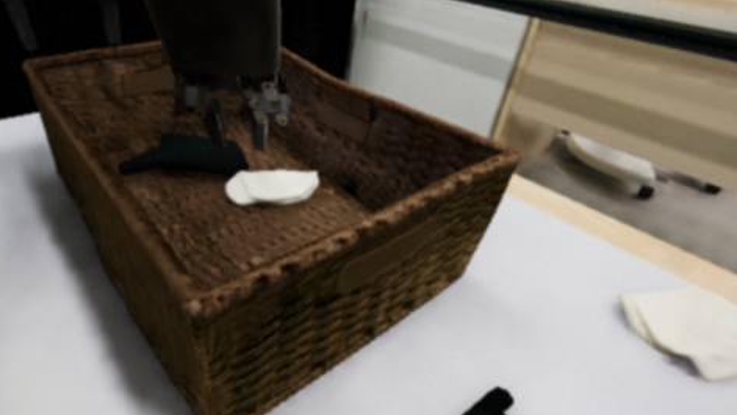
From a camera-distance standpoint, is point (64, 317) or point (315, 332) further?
point (64, 317)

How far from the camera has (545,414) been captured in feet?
0.95

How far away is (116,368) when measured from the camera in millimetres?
259

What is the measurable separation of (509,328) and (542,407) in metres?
0.07

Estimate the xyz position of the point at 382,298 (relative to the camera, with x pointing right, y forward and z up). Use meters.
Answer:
(0.007, 0.299, -0.065)

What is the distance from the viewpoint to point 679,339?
353 millimetres

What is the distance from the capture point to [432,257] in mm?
336

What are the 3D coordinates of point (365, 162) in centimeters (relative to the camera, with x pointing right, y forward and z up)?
(-0.8, 44.3, 4.5)

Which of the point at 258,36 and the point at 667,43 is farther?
the point at 667,43

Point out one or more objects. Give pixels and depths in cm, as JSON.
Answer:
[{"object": "black sock", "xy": [179, 147], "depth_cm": 46.9}, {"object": "cream sock", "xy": [656, 315], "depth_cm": 36.8}]

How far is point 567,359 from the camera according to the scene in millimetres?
331

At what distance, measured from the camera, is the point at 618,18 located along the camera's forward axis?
1036 millimetres

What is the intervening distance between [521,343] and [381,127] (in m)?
0.23

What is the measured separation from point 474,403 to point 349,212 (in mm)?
219

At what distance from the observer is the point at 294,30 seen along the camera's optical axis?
5.375ft

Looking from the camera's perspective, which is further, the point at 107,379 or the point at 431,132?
the point at 431,132

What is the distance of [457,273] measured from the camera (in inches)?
14.92

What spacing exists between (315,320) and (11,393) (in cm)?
20.1
